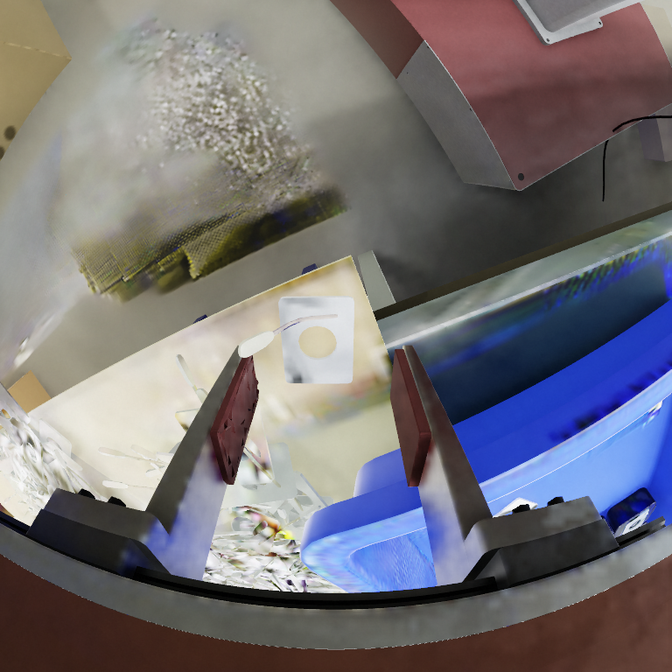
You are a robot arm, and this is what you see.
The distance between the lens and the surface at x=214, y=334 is 5.3 inches.
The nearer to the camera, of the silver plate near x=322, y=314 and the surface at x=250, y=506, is the silver plate near x=322, y=314.
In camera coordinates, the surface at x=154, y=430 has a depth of 6.4 inches.
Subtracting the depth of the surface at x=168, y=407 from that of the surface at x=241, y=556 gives 1.6 inches.
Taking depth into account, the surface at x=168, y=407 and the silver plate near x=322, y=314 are 3.7 inches apart.
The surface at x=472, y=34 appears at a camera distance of 13.7 inches.
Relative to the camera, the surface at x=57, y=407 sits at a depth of 6.3 inches.
